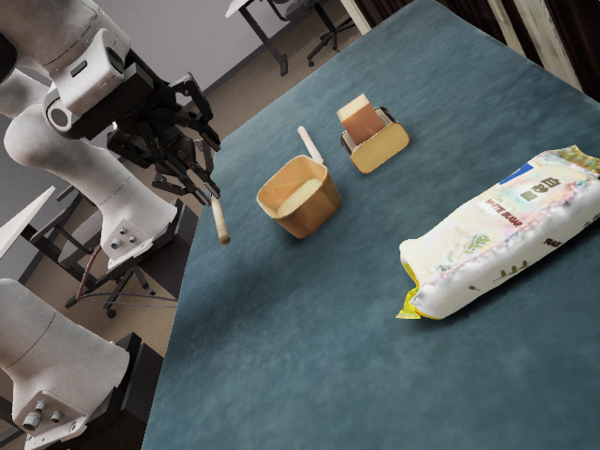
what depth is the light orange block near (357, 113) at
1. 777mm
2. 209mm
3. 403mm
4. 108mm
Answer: 1. 777mm
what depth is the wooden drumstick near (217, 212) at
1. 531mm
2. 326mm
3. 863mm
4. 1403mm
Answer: 3. 863mm
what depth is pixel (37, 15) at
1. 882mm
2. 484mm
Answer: 2. 484mm
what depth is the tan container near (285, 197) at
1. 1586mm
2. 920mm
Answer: 2. 920mm
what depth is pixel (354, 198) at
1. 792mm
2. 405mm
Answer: 1. 792mm
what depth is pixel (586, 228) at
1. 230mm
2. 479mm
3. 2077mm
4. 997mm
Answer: 2. 479mm
